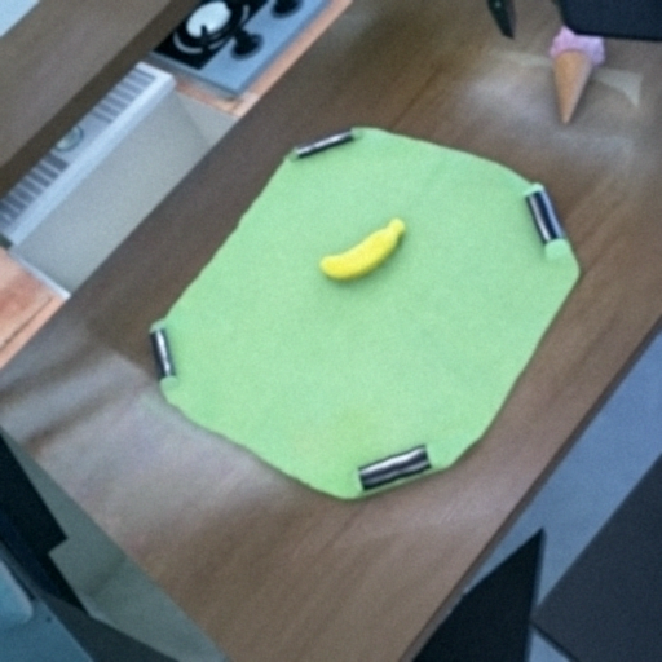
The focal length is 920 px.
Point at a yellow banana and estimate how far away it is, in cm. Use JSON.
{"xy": [374, 257], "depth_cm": 71.2}
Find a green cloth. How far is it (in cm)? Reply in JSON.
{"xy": [233, 348], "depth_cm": 73.3}
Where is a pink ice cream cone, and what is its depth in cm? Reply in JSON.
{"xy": [570, 83], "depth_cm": 73.0}
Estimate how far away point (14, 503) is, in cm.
84.8
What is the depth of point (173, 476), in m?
0.689
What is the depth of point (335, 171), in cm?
80.0
